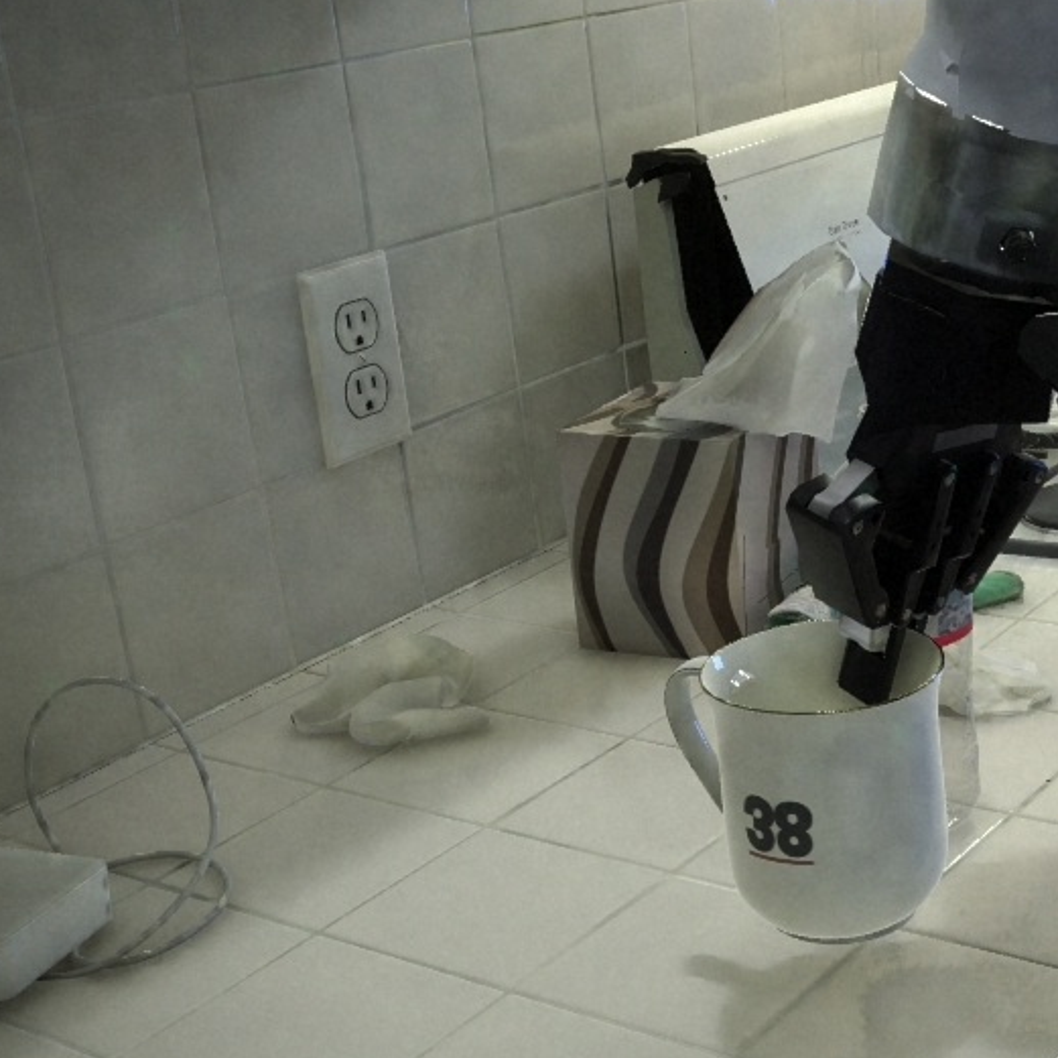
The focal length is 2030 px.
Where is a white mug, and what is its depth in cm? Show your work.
Pixel: (845, 815)
Opposite edges: (802, 621), (810, 941)
Size in pixels = √((810 − 802)² + (941 − 621)²) = 320 px
Physical size ≈ 12.3 cm
Depth = focal length × physical size / size in pixels = 2030 × 12.3 / 320 = 78.0 cm
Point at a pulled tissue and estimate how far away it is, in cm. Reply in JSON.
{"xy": [774, 374], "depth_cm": 110.3}
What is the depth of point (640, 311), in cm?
141.6
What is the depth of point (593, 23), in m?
1.338
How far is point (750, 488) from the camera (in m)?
1.110
